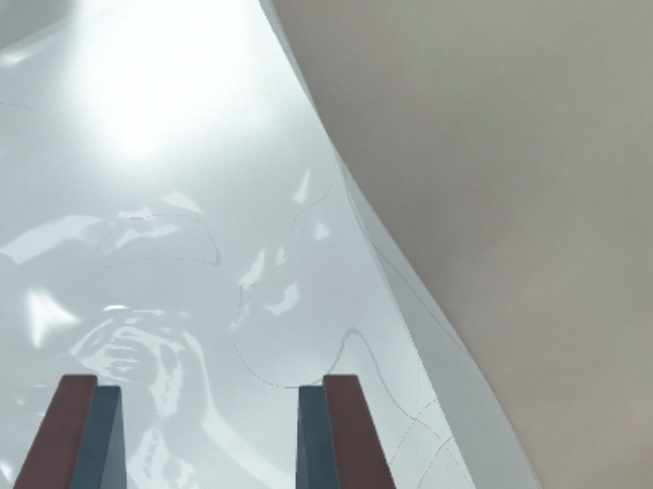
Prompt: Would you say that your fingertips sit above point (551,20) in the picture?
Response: No.

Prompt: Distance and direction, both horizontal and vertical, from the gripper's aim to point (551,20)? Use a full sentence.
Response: Depth aside, aligning with point (551,20) needs a move of 4.4 centimetres right and 4.8 centimetres up.

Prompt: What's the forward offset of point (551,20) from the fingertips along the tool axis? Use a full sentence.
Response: The axial distance from the jaws to point (551,20) is 2.8 centimetres.

